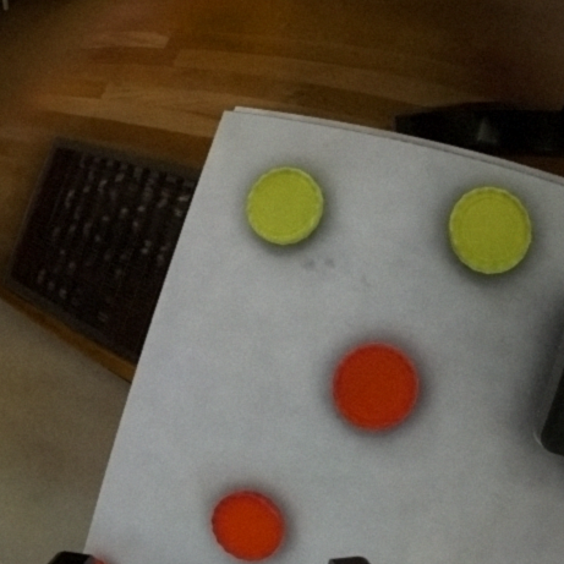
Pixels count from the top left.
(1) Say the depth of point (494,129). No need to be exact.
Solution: roughly 64 centimetres
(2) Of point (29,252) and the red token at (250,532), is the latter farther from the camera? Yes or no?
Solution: no
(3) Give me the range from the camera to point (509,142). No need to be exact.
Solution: roughly 63 centimetres
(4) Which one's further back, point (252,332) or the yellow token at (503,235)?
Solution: point (252,332)
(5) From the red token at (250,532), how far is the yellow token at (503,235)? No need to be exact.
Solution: roughly 16 centimetres
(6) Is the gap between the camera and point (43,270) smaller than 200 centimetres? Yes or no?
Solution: yes
